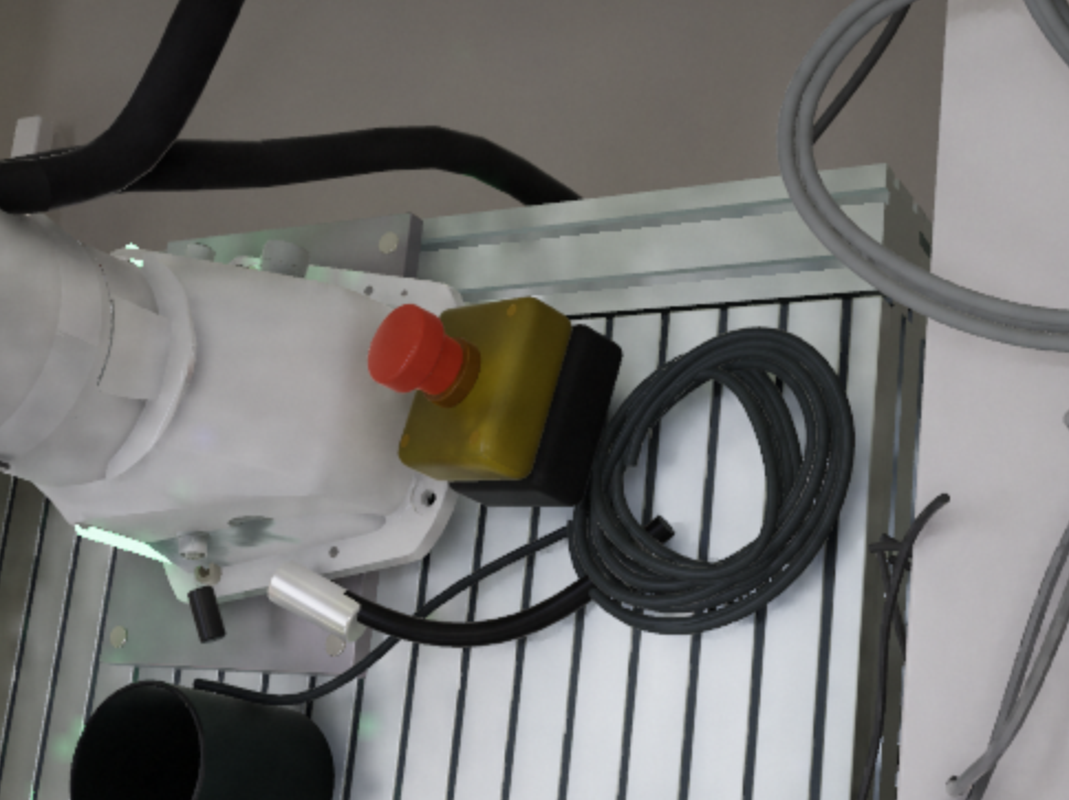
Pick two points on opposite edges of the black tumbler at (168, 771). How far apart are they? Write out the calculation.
Real span ≈ 12.2 cm
Endpoints: (70, 767), (334, 778)
Span in pixels = √((334 − 70)² + (778 − 767)²) = 264 px
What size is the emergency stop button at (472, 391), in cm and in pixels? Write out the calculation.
Real span ≈ 10.8 cm
Endpoints: (368, 362), (603, 427)
Span in pixels = √((603 − 368)² + (427 − 362)²) = 244 px
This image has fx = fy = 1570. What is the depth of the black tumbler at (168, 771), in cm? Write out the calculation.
Depth = focal length × real span / span in pixels = 1570 × 12.2 / 264 = 72.6 cm
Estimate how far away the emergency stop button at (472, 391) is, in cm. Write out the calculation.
Depth = focal length × real span / span in pixels = 1570 × 10.8 / 244 = 69.5 cm
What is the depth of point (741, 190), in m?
0.737
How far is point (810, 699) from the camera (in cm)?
66.5
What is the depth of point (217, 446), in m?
0.701
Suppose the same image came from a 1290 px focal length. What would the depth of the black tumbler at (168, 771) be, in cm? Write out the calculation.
Depth = focal length × real span / span in pixels = 1290 × 12.2 / 264 = 59.6 cm
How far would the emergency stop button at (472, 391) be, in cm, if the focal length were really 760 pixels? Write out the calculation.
Depth = focal length × real span / span in pixels = 760 × 10.8 / 244 = 33.6 cm
